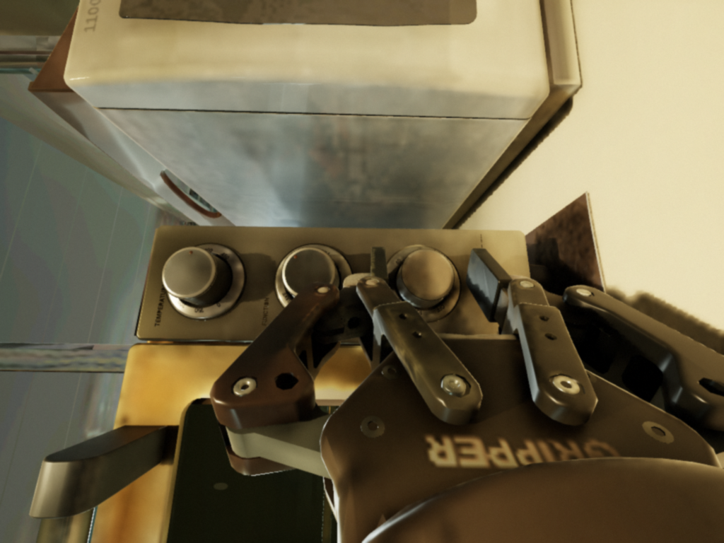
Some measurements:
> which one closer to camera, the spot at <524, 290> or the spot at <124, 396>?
the spot at <524, 290>
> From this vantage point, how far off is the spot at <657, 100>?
5.3 inches
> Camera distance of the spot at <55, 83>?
8.8 inches
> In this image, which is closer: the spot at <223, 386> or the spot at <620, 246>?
the spot at <223, 386>
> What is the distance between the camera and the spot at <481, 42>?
6.8 inches
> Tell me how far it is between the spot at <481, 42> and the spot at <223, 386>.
8.4 inches
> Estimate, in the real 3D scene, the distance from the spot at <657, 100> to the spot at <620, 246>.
2.6 inches
